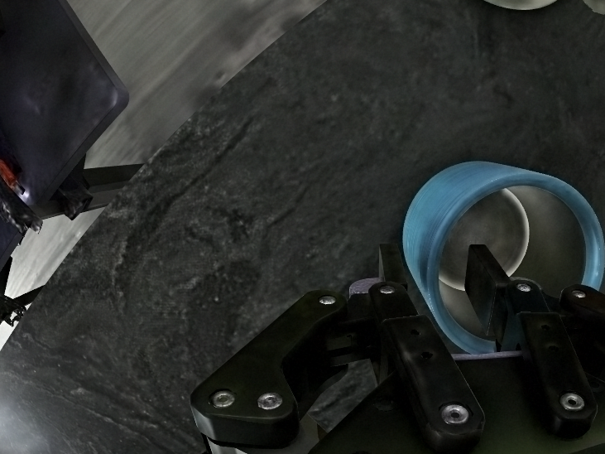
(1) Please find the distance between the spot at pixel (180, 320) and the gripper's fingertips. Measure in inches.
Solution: 7.0
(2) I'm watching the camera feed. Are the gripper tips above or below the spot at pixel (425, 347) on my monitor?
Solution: above
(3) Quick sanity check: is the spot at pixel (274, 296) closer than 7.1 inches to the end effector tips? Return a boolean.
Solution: true
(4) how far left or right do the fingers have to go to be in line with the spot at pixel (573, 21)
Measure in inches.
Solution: right by 4.2
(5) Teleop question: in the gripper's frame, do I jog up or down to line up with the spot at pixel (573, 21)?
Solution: up
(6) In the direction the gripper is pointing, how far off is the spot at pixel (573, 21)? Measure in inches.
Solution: 3.7
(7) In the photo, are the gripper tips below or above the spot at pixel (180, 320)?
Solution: above
